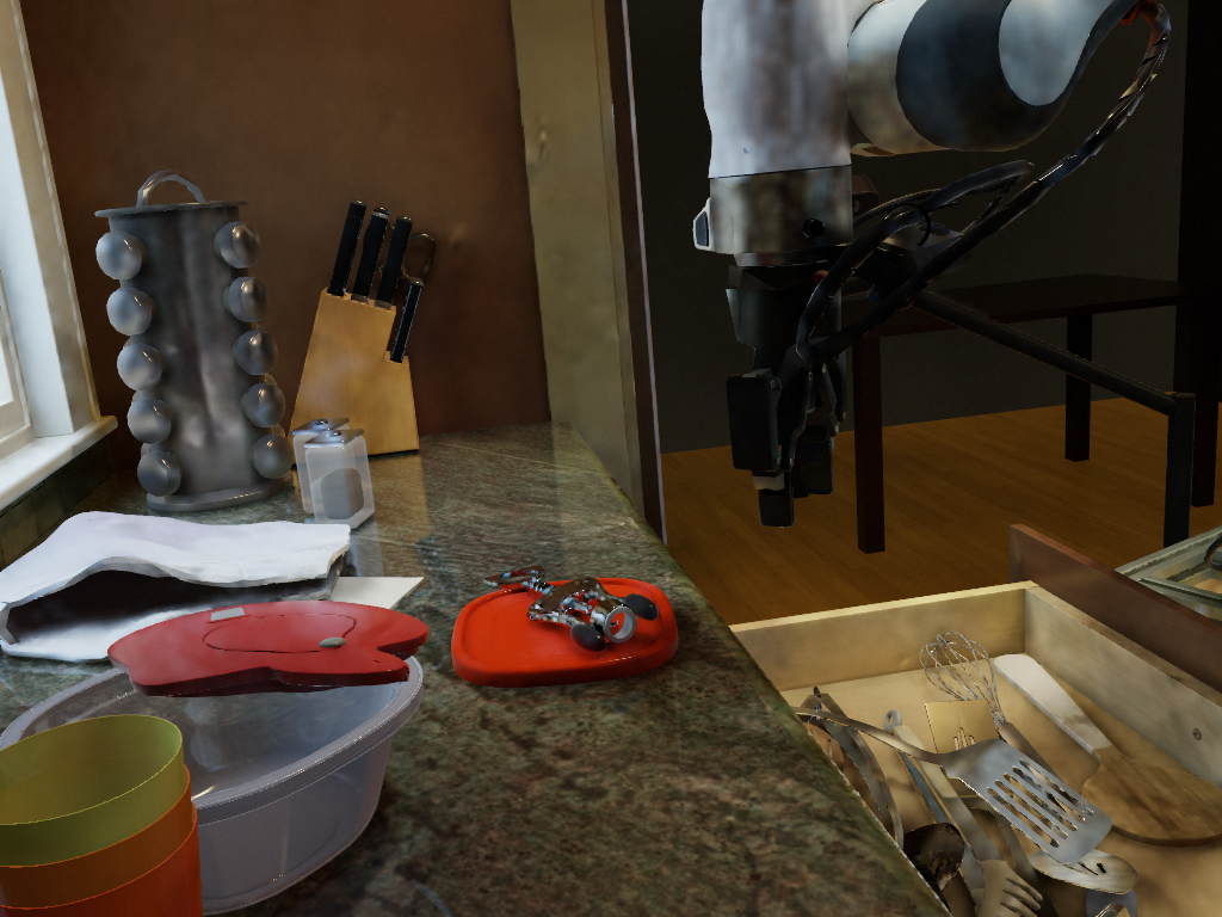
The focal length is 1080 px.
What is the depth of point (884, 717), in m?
0.94
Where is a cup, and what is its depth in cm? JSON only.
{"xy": [152, 842], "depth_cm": 38.4}
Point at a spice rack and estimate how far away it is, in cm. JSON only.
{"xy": [205, 420], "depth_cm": 121.7}
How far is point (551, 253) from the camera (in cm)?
150.3
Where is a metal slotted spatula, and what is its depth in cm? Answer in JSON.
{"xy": [982, 775], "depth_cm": 78.2}
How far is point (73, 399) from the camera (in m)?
1.32
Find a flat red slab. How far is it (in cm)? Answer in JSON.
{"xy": [328, 652], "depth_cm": 52.3}
